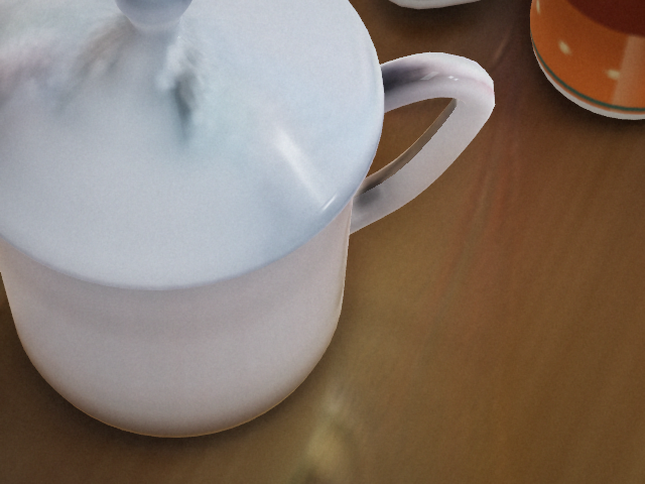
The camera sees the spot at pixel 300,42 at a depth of 41.2 cm.
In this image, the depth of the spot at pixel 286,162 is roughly 40.1 cm.
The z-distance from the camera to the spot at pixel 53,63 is 40.2 cm.
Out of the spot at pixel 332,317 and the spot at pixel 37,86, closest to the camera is the spot at pixel 37,86.
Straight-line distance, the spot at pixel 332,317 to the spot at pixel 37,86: 10.6 cm.
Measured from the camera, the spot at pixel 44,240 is 39.7 cm away.
